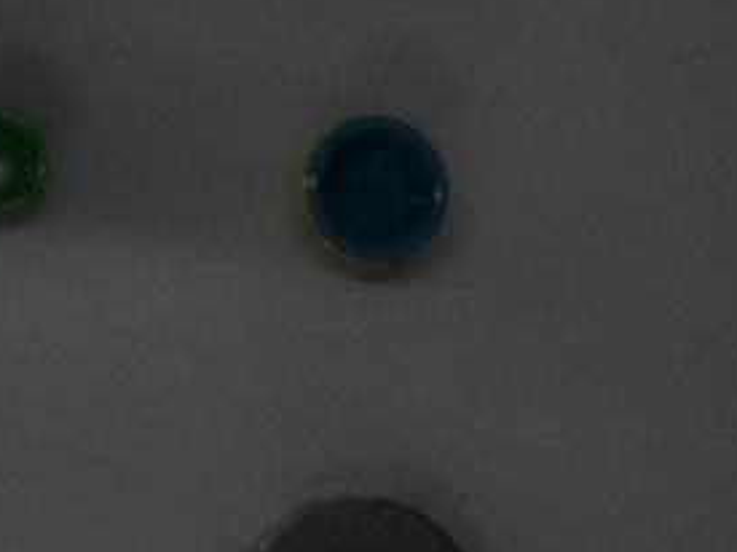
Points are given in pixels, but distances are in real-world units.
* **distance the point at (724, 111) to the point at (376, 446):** 0.304 m
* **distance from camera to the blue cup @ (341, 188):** 0.917 m
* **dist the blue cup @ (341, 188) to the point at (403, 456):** 0.160 m
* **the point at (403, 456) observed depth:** 0.936 m
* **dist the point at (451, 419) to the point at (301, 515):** 0.110 m
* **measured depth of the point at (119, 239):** 0.898 m
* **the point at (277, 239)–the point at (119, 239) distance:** 0.091 m
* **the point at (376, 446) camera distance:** 0.932 m
